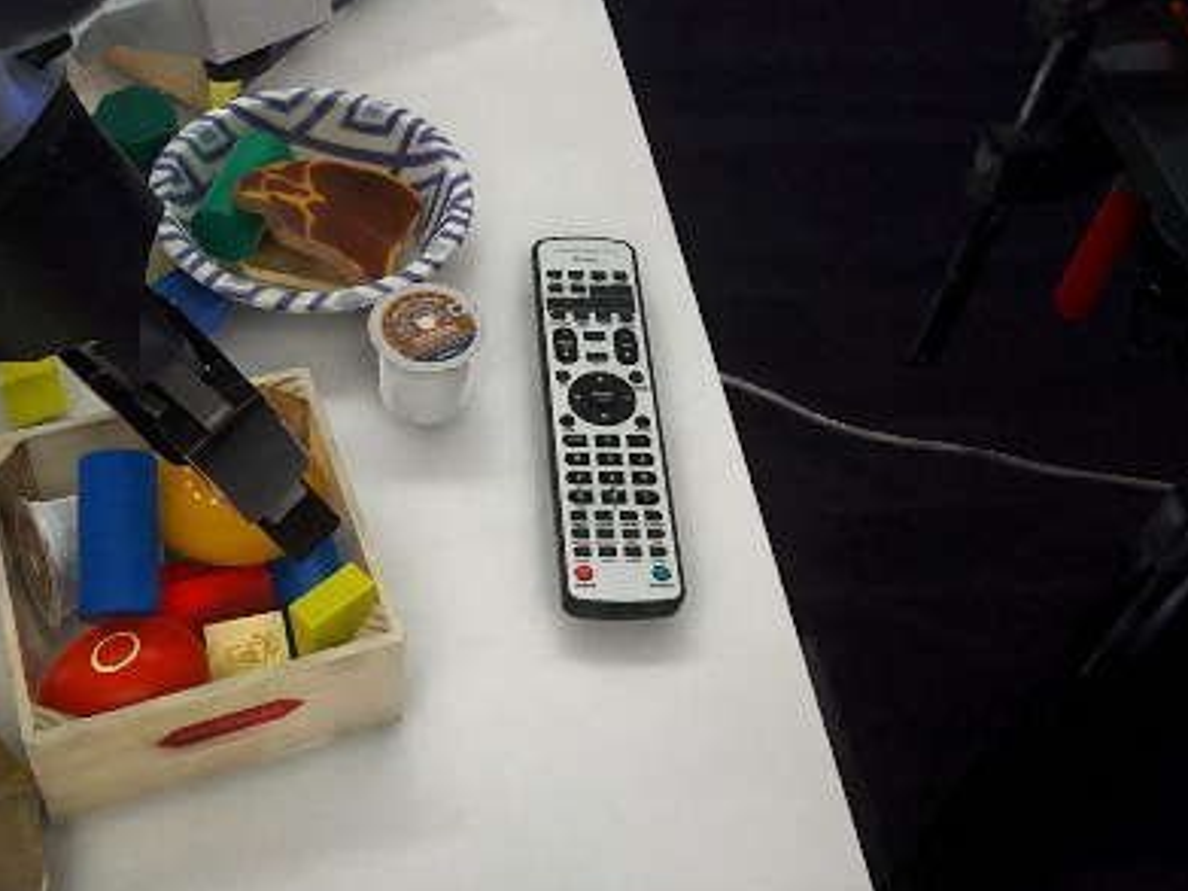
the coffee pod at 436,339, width My estimate is 0.042 m.
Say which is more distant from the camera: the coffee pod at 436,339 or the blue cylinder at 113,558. I'd go with the coffee pod.
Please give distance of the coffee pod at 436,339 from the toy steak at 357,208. It comes to 0.103 m.
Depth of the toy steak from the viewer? Depth: 0.716 m.
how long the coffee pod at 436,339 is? It measures roughly 0.061 m.
